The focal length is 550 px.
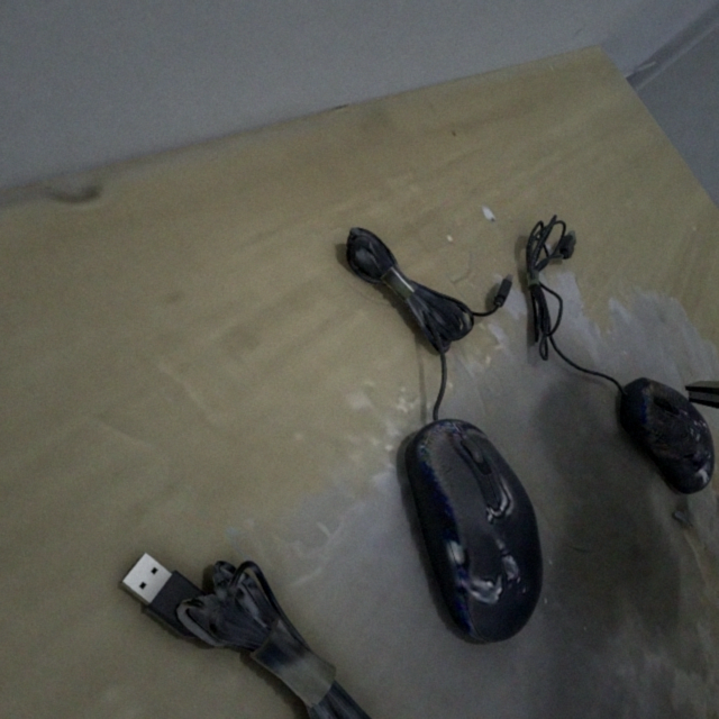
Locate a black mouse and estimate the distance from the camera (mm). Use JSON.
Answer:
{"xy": [493, 508], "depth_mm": 258}

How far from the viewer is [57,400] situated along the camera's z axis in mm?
200

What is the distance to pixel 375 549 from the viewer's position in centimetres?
25.1

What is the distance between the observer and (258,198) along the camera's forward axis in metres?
0.295

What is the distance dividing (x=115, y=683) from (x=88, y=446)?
0.260 feet

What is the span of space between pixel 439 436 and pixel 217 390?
11.1cm

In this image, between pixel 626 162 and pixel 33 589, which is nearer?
pixel 33 589

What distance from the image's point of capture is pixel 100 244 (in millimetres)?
233

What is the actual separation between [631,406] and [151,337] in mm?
339

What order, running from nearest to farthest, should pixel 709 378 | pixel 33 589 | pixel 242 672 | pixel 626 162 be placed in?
pixel 33 589 < pixel 242 672 < pixel 709 378 < pixel 626 162

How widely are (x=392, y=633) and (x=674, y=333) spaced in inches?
17.30

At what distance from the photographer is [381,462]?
272mm

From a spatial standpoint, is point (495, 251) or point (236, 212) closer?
point (236, 212)

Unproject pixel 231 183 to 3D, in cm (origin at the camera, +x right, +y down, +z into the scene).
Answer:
(-6.7, -9.3, 28.8)

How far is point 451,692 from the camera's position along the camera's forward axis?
24.4cm

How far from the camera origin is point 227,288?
0.857 ft

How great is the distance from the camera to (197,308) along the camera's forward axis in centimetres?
24.8

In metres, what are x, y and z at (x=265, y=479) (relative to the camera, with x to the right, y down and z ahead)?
(-0.040, 0.051, 0.234)
